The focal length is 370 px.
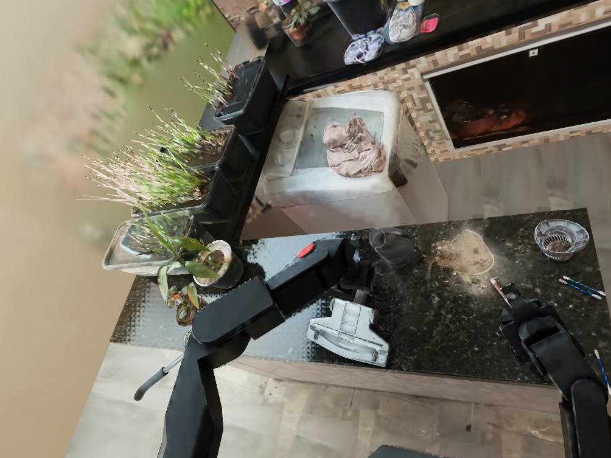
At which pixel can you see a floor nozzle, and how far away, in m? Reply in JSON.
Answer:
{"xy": [359, 334], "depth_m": 0.927}

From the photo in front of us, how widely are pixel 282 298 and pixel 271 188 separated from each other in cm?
83.6

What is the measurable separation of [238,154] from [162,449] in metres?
1.042

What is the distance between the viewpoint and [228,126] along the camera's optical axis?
4.787ft

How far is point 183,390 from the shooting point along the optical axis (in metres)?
0.710

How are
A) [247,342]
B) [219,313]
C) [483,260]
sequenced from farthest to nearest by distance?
[483,260] > [247,342] > [219,313]

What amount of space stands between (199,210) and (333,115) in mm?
706

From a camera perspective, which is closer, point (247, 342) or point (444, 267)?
point (247, 342)

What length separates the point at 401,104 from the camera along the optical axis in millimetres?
1490

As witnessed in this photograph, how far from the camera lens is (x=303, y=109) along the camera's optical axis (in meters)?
1.661

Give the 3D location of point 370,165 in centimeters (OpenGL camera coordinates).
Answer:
(24.3, 23.6, -137.5)

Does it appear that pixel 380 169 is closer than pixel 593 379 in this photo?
No

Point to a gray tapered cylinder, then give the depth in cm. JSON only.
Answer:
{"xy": [398, 246], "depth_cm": 89.0}

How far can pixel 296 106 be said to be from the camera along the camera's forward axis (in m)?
1.678

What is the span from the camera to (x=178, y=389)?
0.713 meters

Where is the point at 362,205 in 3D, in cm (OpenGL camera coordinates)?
(23.3, 9.5, -152.0)

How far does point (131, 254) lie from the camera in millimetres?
1387

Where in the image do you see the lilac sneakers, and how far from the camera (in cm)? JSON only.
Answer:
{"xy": [363, 47], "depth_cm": 163.8}

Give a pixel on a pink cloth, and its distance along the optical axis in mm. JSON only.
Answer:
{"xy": [350, 155], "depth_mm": 1416}

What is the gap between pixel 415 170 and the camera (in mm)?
1566

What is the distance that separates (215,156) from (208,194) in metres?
0.212
